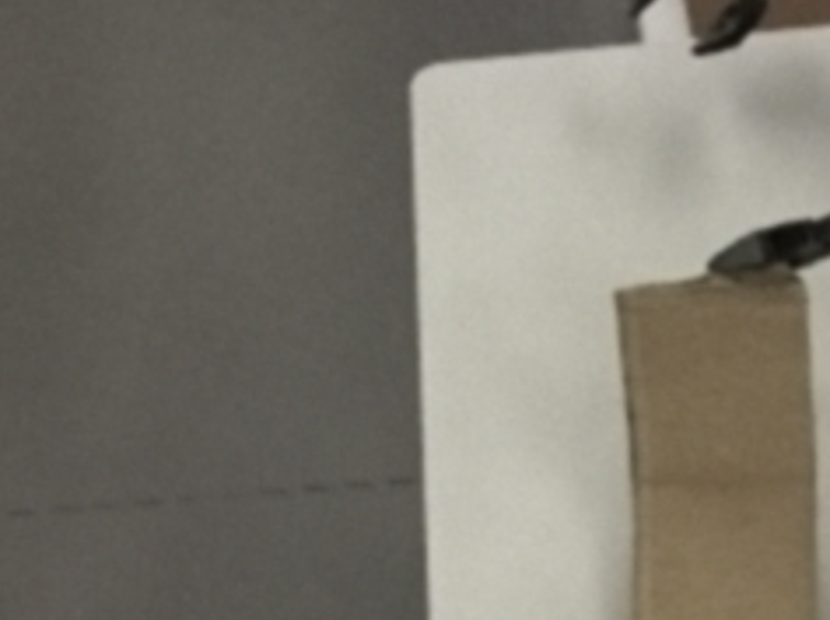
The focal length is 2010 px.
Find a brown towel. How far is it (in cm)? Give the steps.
Pixel: (754, 611)
Edge pixels: (630, 487), (815, 480)
Size in the image = √((815 - 630)² + (487 - 480)²) = 185 px
True size ≈ 16.8 cm
Depth = focal length × true size / size in the image = 2010 × 16.8 / 185 = 182.5 cm
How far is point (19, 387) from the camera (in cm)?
315.6
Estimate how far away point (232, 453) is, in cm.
304.8
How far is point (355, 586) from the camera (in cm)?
288.5
